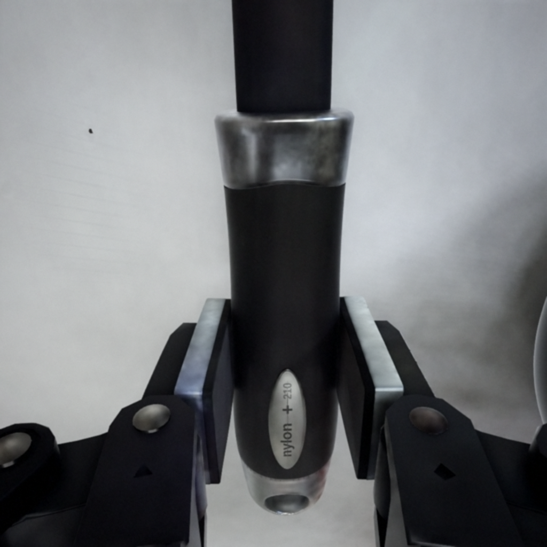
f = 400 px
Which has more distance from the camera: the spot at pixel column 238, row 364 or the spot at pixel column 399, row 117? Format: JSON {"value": "spot at pixel column 399, row 117"}
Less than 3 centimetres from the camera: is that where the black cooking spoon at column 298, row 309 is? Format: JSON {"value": false}
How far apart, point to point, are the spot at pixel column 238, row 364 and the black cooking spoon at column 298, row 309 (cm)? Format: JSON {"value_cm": 2.3}
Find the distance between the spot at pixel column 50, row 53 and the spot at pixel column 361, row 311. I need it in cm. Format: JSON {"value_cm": 13.6}
